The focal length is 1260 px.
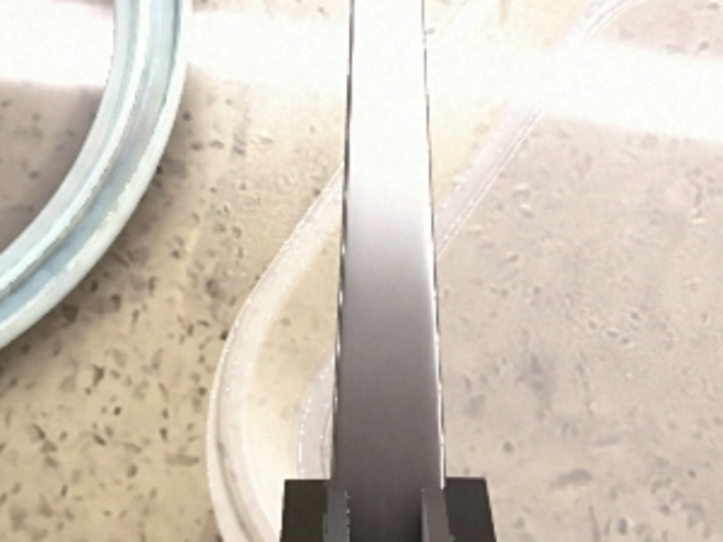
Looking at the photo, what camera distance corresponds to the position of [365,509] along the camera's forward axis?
0.448ft

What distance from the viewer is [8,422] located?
270 mm

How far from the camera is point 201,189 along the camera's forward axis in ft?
0.937

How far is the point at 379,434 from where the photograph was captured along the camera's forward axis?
0.457 feet

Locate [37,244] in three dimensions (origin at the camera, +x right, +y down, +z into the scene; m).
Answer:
(-0.069, -0.005, 0.270)

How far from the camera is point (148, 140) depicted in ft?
0.921

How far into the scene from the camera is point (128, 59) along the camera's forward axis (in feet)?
0.941

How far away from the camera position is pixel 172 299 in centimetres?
27.8

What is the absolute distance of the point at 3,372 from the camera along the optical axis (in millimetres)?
273

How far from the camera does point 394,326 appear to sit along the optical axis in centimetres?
14.3
